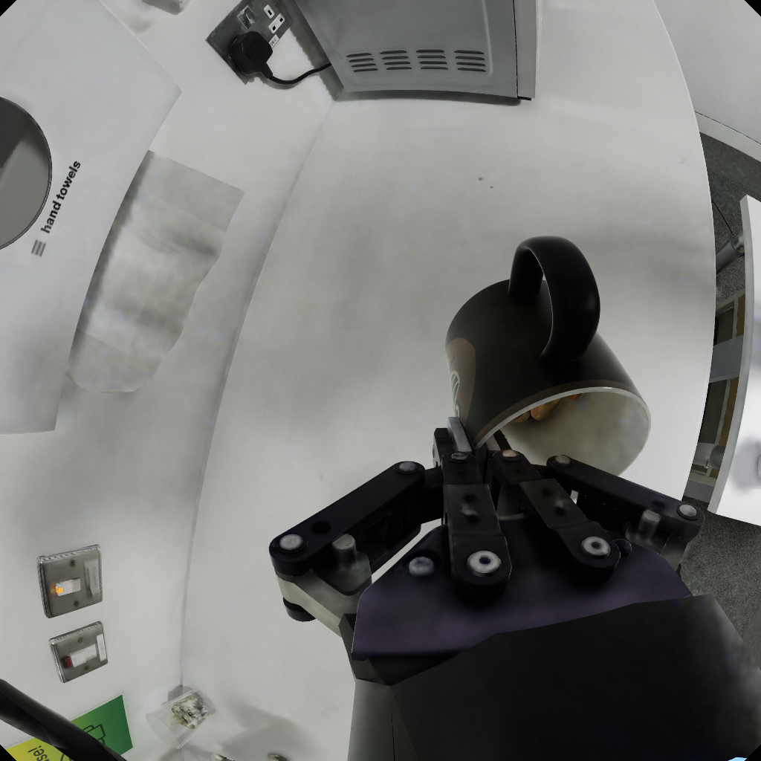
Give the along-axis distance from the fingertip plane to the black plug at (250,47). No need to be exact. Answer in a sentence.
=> The remaining forward travel before the fingers are even with the black plug at (250,47) is 0.20m.
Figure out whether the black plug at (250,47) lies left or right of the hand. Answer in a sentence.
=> The black plug at (250,47) lies to the gripper's left.
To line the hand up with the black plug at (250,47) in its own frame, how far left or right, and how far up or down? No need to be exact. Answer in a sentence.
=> Aligning the claw with the black plug at (250,47) in the end effector's frame takes 0.19m left and 0.35m up.
